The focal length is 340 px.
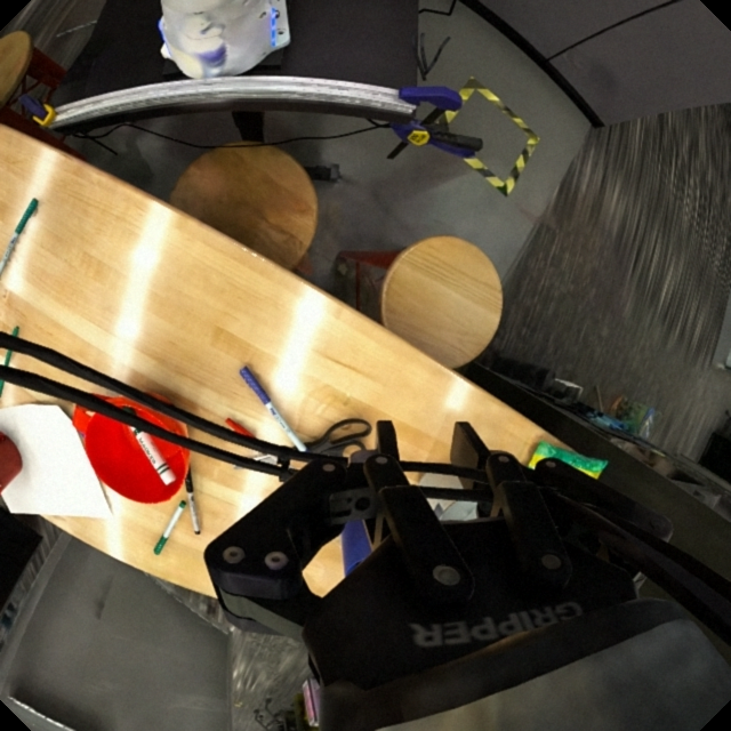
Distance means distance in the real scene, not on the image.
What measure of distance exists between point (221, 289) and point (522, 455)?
1.813 ft

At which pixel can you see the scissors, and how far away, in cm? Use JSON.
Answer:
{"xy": [342, 443], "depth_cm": 45.7}

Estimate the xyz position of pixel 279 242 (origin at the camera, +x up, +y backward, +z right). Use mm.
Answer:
(254, -659, -178)

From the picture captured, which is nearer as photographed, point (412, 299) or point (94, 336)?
point (94, 336)

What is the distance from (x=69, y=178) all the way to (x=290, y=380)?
41.8 cm

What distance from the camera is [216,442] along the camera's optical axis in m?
0.424

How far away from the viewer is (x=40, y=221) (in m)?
0.278

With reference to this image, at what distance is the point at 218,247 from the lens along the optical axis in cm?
35.8

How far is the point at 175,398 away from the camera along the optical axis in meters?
0.395

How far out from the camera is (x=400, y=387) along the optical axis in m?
0.462

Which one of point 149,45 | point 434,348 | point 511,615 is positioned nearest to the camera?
point 511,615

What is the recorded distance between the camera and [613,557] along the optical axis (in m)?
0.071

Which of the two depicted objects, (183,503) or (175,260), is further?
(183,503)

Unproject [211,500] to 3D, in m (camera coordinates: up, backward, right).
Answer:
(-0.202, -0.447, -0.229)

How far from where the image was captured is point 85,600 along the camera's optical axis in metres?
0.809

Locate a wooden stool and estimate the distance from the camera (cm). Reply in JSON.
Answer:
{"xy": [454, 288], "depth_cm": 77.9}

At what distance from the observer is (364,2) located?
1.039 ft

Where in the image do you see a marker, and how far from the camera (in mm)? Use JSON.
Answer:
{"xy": [168, 472], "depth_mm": 357}

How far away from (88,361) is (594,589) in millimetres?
519

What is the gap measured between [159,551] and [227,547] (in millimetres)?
554
